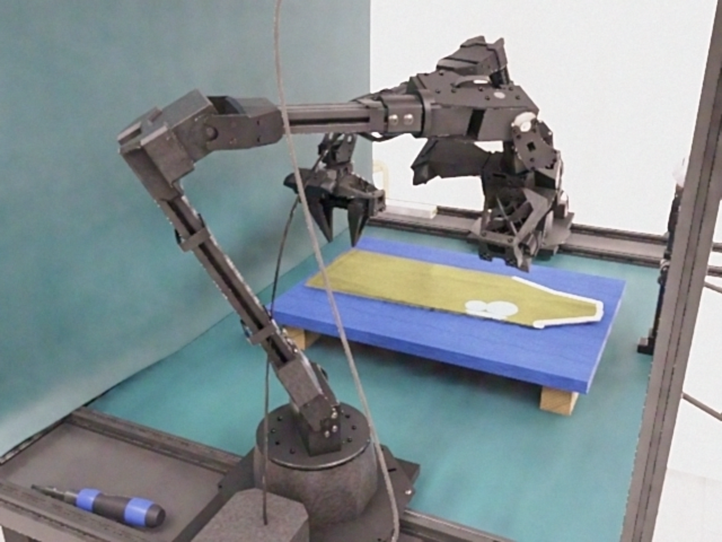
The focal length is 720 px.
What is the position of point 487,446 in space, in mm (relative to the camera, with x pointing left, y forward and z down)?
(-161, 919, 223)

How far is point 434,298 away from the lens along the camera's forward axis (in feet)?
3.738

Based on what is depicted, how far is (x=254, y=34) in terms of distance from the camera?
1.265m

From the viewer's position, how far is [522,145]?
0.705m

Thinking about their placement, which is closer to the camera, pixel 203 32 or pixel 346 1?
pixel 203 32

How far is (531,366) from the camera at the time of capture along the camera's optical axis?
96.4 centimetres

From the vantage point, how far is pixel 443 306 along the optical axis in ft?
3.655

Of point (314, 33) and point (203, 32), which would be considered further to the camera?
point (314, 33)

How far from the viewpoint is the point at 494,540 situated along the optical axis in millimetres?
749

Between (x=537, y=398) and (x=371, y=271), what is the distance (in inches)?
14.33

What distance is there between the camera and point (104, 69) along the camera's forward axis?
0.963 m

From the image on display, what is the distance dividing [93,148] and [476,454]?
2.102ft

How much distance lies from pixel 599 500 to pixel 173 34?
86.1 centimetres

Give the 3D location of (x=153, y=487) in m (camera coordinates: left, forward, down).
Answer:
(0.243, 0.850, 0.254)

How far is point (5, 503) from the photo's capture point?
818 millimetres

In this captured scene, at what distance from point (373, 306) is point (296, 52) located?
0.568m

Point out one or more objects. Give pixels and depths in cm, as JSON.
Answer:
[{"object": "screwdriver", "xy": [119, 508], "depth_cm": 78.4}, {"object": "white carton", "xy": [389, 208], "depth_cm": 178.4}, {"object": "cloth", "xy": [437, 279], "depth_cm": 120.8}]

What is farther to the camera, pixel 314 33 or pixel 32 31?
pixel 314 33
